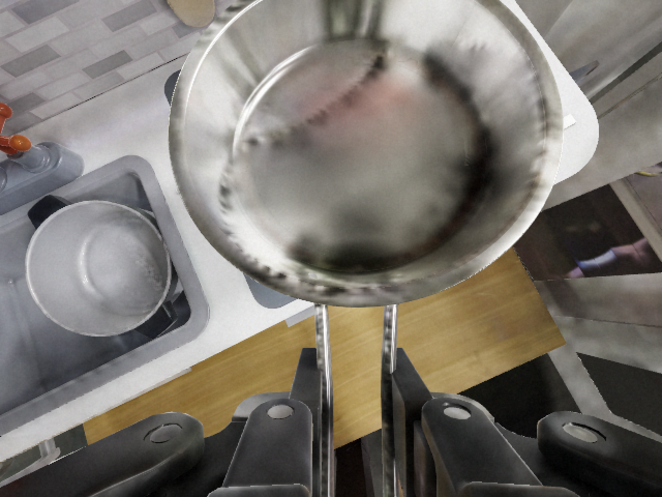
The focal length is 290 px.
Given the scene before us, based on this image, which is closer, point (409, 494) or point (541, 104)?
point (409, 494)

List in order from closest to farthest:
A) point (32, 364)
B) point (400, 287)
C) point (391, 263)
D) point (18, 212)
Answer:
point (400, 287), point (391, 263), point (18, 212), point (32, 364)

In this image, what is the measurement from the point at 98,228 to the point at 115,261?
39 mm

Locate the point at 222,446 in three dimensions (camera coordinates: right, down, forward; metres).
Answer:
(-0.020, 0.036, 0.053)

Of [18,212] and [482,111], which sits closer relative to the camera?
[482,111]

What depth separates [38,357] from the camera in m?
0.32

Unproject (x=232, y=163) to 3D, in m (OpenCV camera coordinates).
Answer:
(-0.039, -0.034, 0.115)

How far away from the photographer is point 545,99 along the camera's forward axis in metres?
0.09

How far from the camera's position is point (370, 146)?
0.12 meters

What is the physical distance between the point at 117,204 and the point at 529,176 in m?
0.31

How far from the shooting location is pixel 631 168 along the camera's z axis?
0.52m

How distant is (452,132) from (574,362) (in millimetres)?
1140

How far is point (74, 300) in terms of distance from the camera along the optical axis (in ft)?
0.96

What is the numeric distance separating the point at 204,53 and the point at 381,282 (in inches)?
3.79

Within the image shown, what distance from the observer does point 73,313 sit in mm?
281

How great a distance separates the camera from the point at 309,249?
11.0cm

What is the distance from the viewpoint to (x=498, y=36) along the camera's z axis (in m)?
0.10

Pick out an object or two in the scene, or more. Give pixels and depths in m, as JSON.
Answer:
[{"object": "grey pot", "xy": [108, 263], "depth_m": 0.318}, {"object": "silver frying pan", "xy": [403, 136], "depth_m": 0.115}, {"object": "orange cross faucet handle", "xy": [9, 148], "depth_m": 0.233}]
